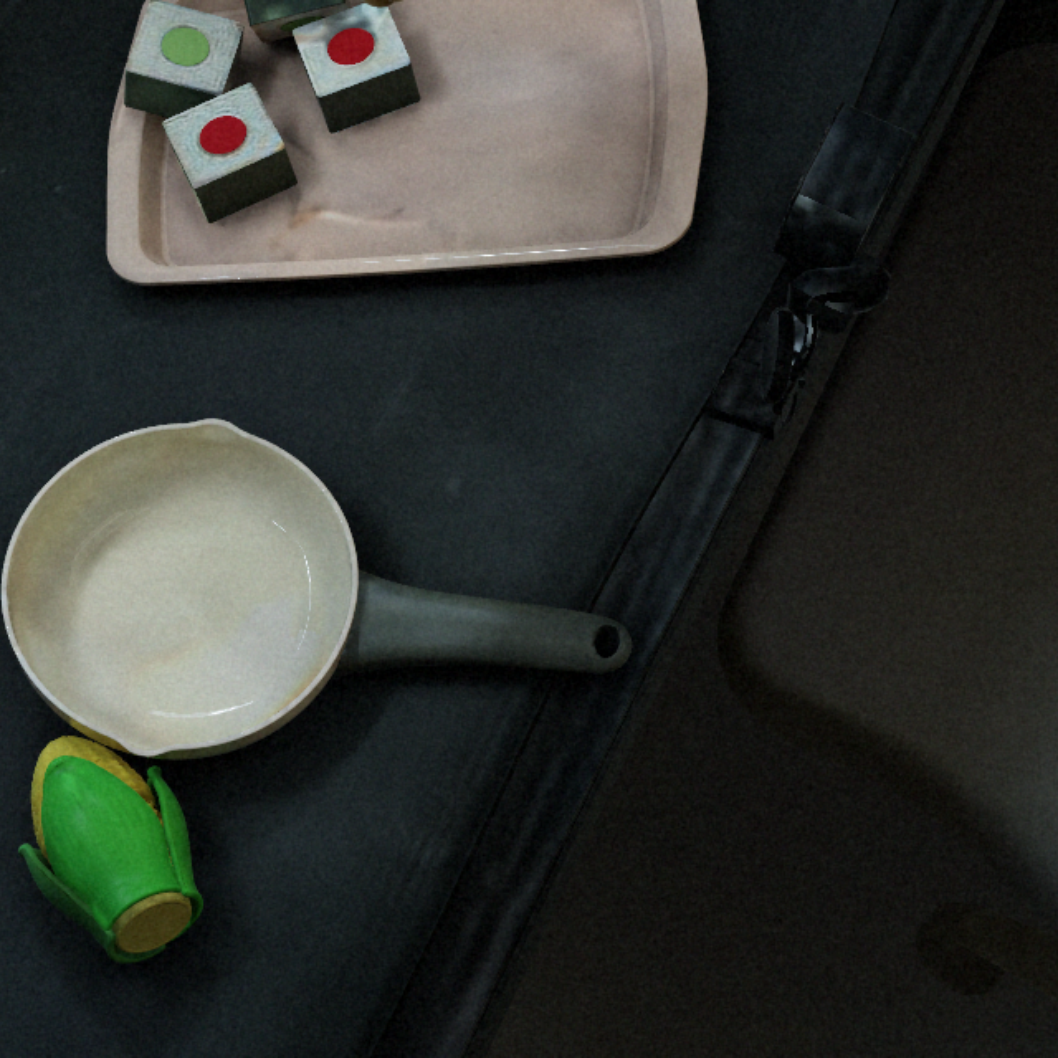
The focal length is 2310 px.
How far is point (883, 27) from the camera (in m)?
0.863
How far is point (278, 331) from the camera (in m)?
0.842
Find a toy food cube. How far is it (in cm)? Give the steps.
Position in the image: (192, 55)
Edges: (132, 50), (234, 78)
Size in the image = sqrt((234 - 132)^2 + (78 - 50)^2) = 106 px
Physical size ≈ 4.3 cm
Depth = focal length * physical size / size in the image = 2310 * 4.3 / 106 = 93.7 cm
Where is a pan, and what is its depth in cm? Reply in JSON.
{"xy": [176, 590], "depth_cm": 78.3}
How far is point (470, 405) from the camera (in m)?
0.812
